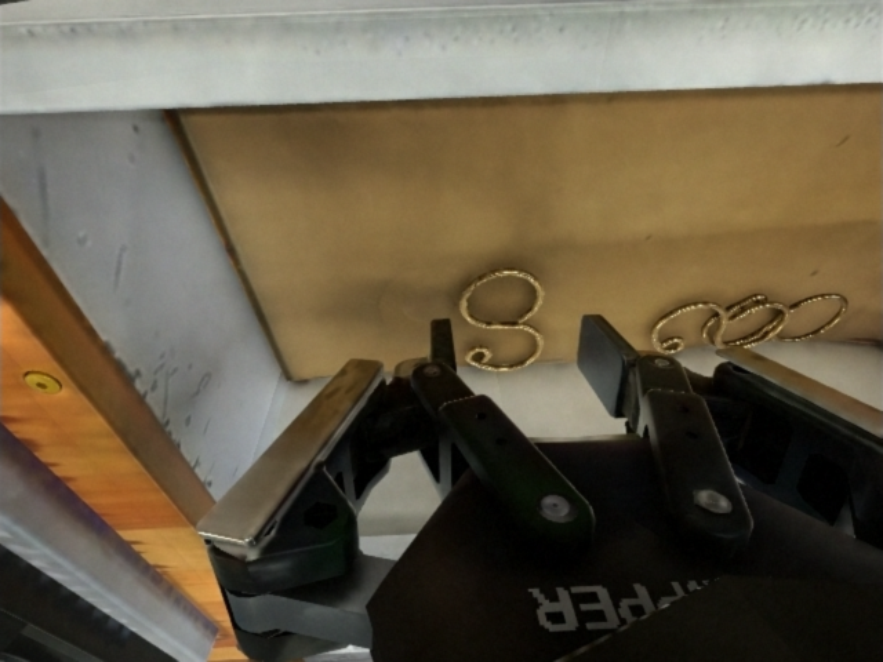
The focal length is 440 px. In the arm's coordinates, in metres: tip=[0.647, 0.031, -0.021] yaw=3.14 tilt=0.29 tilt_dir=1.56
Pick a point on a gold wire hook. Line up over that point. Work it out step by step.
Gold wire hook: pixel (811, 299)
Going straight down, the gripper lands at: (502, 286)
Error right in the image ~ 0.154 m
Error up in the image ~ -0.019 m
Image right, in the arm's axes = (cos(yaw), sin(yaw)) = (cos(3.14), sin(3.14)) = (-1.000, 0.002)
Image up, in the arm's axes = (-sin(yaw), cos(yaw)) = (-0.002, -1.000)
Move = error right * image right + error up * image up = 0.154 * (-1.000, 0.002) + (-0.019) * (-0.002, -1.000) = (-0.154, 0.019) m
Target = tip + move = (0.647, 0.031) + (-0.154, 0.019) = (0.493, 0.050) m
Length of the move = sqrt((-0.154)**2 + 0.019**2) = 0.155 m
Lined up to begin with (within 0.02 m)? 0.155 >= 0.02, so no
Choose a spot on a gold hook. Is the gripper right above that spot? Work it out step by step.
Gold hook: pixel (465, 309)
Going straight down, the gripper lands at: (502, 286)
Error right in the image ~ -0.016 m
Error up in the image ~ -0.009 m
Image right, in the arm's axes = (cos(yaw), sin(yaw)) = (cos(3.14), sin(3.14)) = (-1.000, 0.002)
Image up, in the arm's axes = (-sin(yaw), cos(yaw)) = (-0.002, -1.000)
Move = error right * image right + error up * image up = -0.016 * (-1.000, 0.002) + (-0.009) * (-0.002, -1.000) = (0.016, 0.009) m
Target = tip + move = (0.647, 0.031) + (0.016, 0.009) = (0.663, 0.040) m
Length of the move = sqrt(0.016**2 + 0.009**2) = 0.018 m
Lined up (within 0.02 m)? 0.018 < 0.02, so yes
